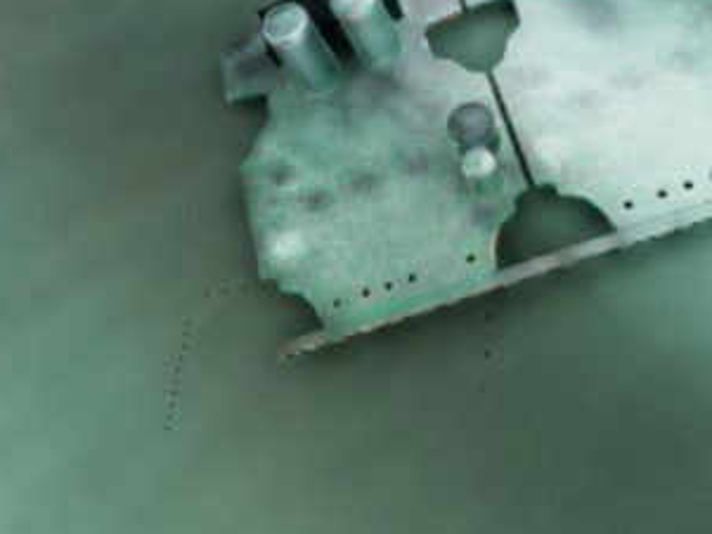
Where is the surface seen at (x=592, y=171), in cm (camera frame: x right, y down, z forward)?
(4.7, -1.9, 18.0)

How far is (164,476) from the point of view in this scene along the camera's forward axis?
0.191 meters

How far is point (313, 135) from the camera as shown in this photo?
0.203 metres

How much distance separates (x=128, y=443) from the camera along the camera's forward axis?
196 millimetres

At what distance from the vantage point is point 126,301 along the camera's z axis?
0.684 feet

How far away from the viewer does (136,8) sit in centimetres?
23.9

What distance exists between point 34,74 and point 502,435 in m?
0.159

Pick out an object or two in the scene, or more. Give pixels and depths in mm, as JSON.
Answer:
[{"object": "circuit board", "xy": [400, 147], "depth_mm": 195}]

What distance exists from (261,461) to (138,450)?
29 mm

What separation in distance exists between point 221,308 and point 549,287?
0.071 m

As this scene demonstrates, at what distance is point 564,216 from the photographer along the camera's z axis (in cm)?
18.3

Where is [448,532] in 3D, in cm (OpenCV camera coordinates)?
(1.6, 4.7, 17.1)

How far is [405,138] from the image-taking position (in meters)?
0.195

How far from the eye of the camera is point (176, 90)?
22.5 cm

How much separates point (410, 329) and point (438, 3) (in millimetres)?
76
